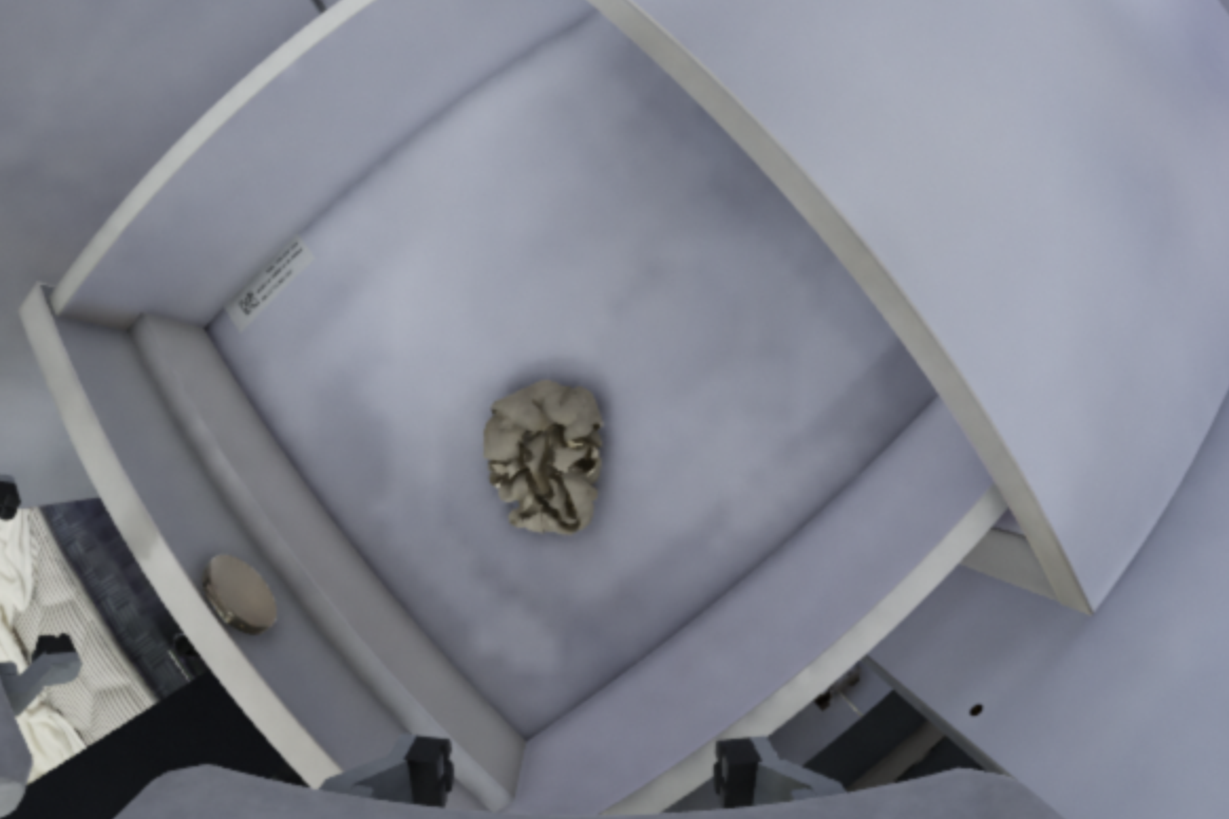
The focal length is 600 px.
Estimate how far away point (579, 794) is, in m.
0.252
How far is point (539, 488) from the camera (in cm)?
33.6
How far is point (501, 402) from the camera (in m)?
0.334
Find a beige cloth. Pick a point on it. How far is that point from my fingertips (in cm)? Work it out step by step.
Where the fingertips would meet: pixel (583, 761), depth ≈ 15.7 cm
Beige cloth: pixel (539, 454), depth ≈ 32.7 cm
Ahead = object depth − fingertip depth = 32.7 − 15.7 = 17.0 cm
Right of the fingertips ≈ -2.6 cm
Down from the fingertips ≈ -8.0 cm
Total distance = √(ahead² + right² + down²) = √(17.0² + (-2.6)² + (-8.0)²) = 19.0 cm
